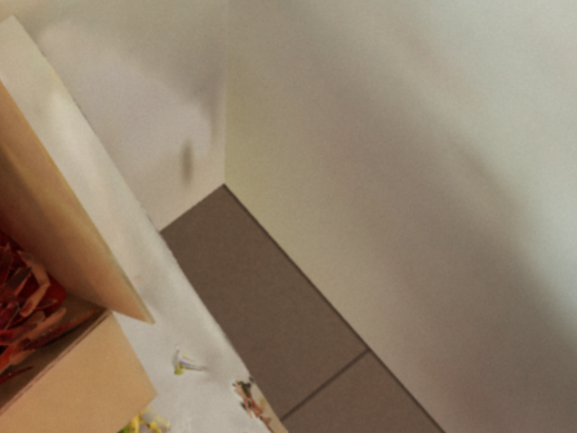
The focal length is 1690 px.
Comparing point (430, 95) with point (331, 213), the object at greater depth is point (331, 213).
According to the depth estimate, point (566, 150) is 1.36 m from the camera.
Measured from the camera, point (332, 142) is 1.80 m away.
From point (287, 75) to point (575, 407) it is 0.46 m.
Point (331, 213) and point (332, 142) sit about 0.17 m from each other.
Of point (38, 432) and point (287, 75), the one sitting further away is point (287, 75).
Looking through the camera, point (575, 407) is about 1.70 m away.
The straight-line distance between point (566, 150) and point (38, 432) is 0.48 m.
